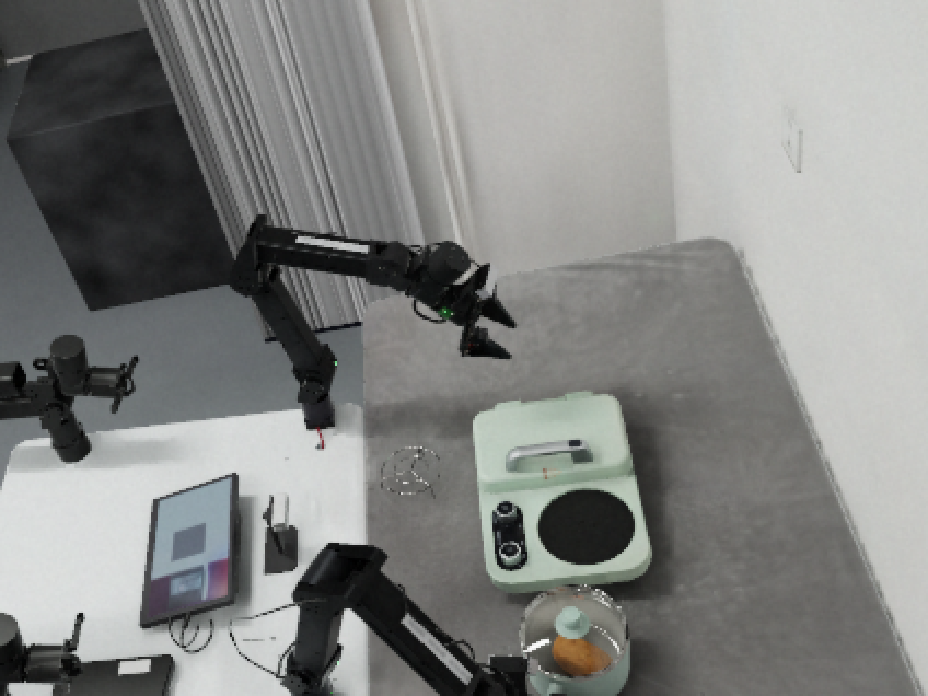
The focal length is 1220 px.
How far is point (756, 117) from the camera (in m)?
2.11
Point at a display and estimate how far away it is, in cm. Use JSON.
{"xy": [193, 524], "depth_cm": 216.6}
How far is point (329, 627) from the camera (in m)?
1.65
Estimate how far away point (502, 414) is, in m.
2.14
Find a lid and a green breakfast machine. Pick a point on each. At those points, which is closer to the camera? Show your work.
Lid: at (567, 633), depth: about 175.8 cm
Green breakfast machine: at (535, 462), depth: about 204.2 cm
Depths: 175.8 < 204.2
Closer: lid
